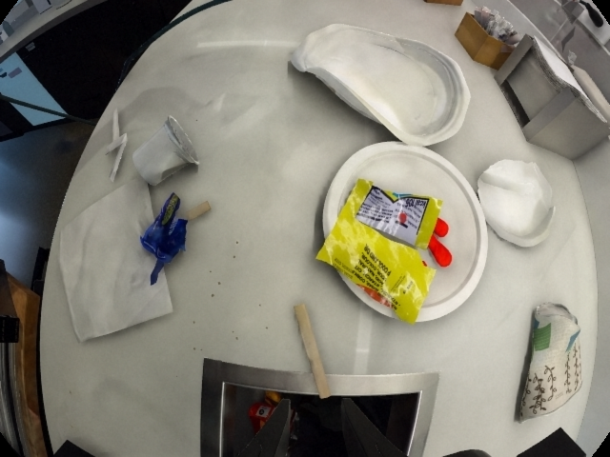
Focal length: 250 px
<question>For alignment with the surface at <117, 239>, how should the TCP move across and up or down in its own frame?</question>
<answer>16.9cm left, 7.6cm up</answer>
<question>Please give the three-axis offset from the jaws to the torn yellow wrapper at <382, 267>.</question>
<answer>4.7cm right, 6.1cm up, 6.1cm forward</answer>
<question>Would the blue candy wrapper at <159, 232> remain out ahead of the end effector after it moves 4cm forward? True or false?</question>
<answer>True</answer>
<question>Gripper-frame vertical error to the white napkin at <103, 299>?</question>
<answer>2.9cm up</answer>
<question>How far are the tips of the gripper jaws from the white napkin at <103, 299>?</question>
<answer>18.4cm</answer>
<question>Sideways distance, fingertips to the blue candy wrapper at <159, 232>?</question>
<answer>11.8cm left</answer>
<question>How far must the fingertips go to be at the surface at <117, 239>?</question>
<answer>20.0cm</answer>
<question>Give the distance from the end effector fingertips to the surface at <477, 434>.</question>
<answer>19.4cm</answer>
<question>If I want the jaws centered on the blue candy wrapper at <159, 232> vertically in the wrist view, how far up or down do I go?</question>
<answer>8.3cm up</answer>
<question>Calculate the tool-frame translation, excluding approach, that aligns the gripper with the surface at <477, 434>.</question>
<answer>16.0cm right, 10.8cm down</answer>
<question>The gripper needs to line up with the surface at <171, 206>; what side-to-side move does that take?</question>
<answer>11.4cm left</answer>
